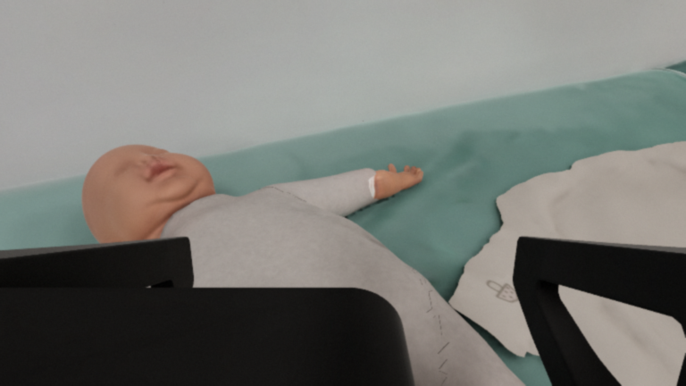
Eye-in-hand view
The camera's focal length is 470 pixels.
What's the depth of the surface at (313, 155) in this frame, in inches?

About 22.3 inches.

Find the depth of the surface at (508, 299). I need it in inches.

14.9 inches from the camera.

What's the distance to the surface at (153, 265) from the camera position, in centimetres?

10.4 centimetres, roughly.

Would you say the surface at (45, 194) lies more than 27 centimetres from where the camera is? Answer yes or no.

Yes

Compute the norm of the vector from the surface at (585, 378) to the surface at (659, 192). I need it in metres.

Just about 0.474 metres.

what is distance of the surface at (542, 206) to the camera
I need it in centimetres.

Somewhere near 46.5 centimetres.

